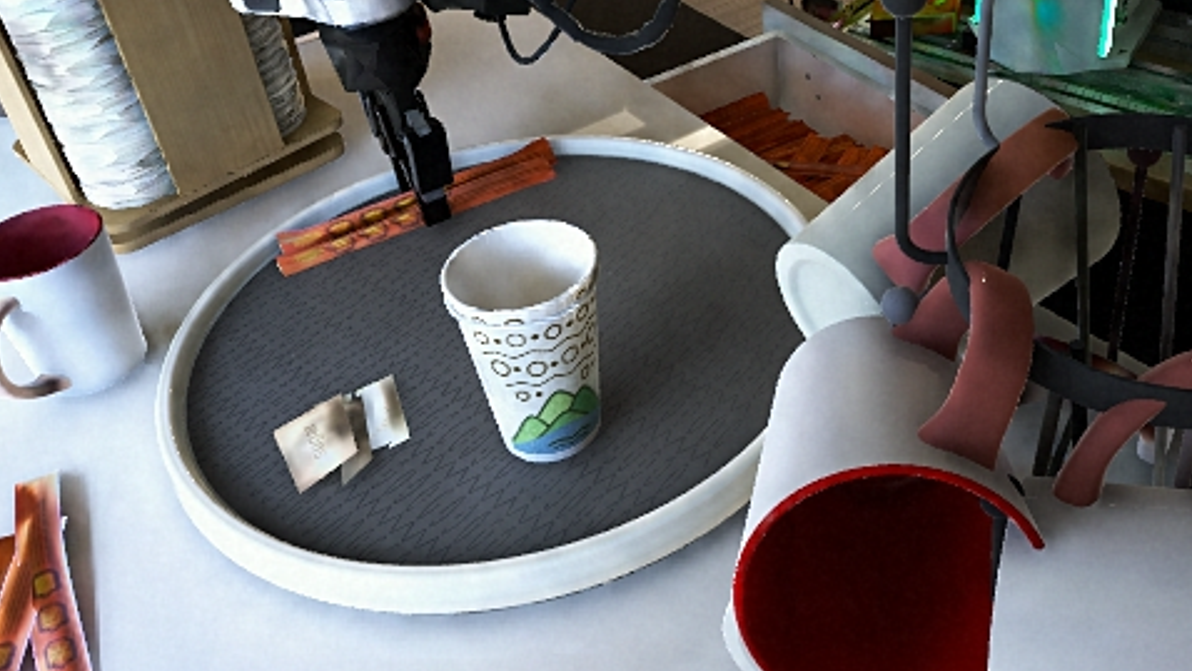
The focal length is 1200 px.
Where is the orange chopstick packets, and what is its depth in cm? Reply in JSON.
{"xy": [332, 248], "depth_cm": 90.0}
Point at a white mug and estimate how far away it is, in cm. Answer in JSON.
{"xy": [68, 278], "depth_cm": 77.7}
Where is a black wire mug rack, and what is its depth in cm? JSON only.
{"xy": [1053, 380], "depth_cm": 33.1}
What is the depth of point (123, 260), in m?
0.96
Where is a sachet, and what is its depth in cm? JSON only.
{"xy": [305, 440], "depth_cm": 73.3}
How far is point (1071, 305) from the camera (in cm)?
136.3
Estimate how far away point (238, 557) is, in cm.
67.5
